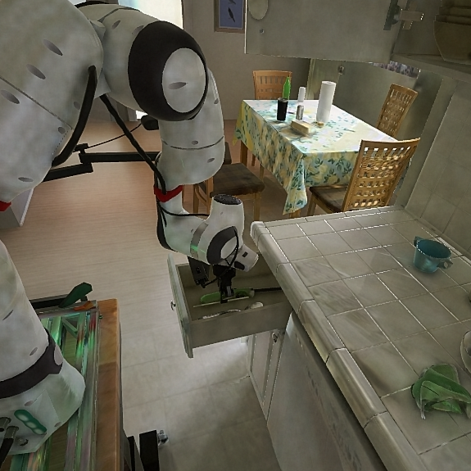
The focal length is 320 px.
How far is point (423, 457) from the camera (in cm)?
56.1
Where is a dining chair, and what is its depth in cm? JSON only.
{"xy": [330, 204], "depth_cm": 226.9}
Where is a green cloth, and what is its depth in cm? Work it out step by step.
Position in the image: (442, 391)
Edge pixels: (418, 406), (461, 386)
Size in pixels = √((461 - 418)² + (406 - 386)²) = 47 px
Actual size ≈ 8.9 cm
Depth = focal length · actual size / size in pixels = 320 · 8.9 / 47 = 60.6 cm
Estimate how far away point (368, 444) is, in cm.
64.6
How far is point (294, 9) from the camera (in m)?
0.73
